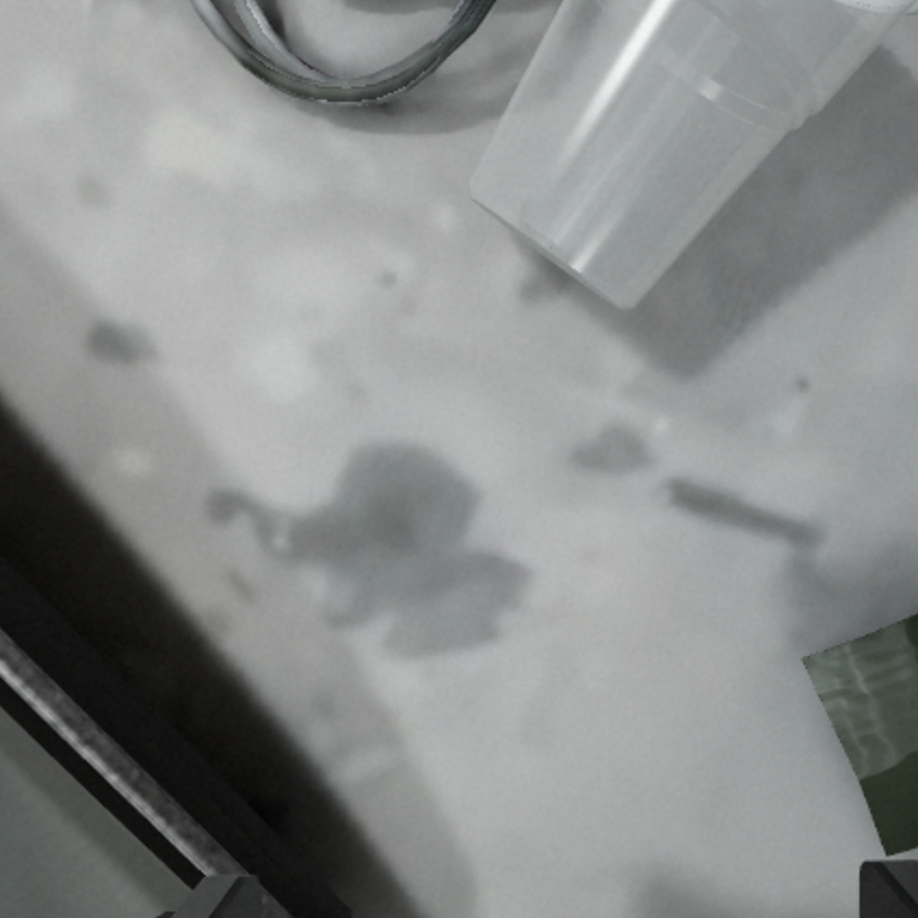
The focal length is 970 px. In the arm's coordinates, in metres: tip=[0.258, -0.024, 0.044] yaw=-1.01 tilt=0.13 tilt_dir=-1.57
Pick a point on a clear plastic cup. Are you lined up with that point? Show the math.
Clear plastic cup: pixel (589, 133)
Spot straight below the gripper: (495, 668)
Gap right in the image ≈ 0.023 m
Gap up in the image ≈ 0.130 m
Image right, in the arm's axes = (cos(yaw), sin(yaw)) = (cos(-1.01), sin(-1.01)) = (0.532, -0.847)
Image up, in the arm's axes = (-sin(yaw), cos(yaw)) = (0.847, 0.532)
Move = gap right × image right + gap up × image up = 0.023 × (0.532, -0.847) + 0.130 × (0.847, 0.532) = (0.122, 0.050) m
New position = tip + move = (0.258, -0.024) + (0.122, 0.050) = (0.380, 0.026) m
Distance to move = √(0.122² + 0.050²) = 0.132 m
Lined up (within 0.02 m)? 0.132 ≥ 0.02, so no
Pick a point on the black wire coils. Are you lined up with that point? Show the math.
Black wire coils: pixel (280, 74)
Spot straight below the gripper: (495, 668)
Gap right in the image ≈ -0.047 m
Gap up in the image ≈ 0.157 m
Image right, in the arm's axes = (cos(yaw), sin(yaw)) = (cos(-1.01), sin(-1.01)) = (0.532, -0.847)
Image up, in the arm's axes = (-sin(yaw), cos(yaw)) = (0.847, 0.532)
Move = gap right × image right + gap up × image up = -0.047 × (0.532, -0.847) + 0.157 × (0.847, 0.532) = (0.108, 0.123) m
New position = tip + move = (0.258, -0.024) + (0.108, 0.123) = (0.366, 0.099) m
Distance to move = √(0.108² + 0.123²) = 0.164 m
Lined up (within 0.02 m)? 0.164 ≥ 0.02, so no
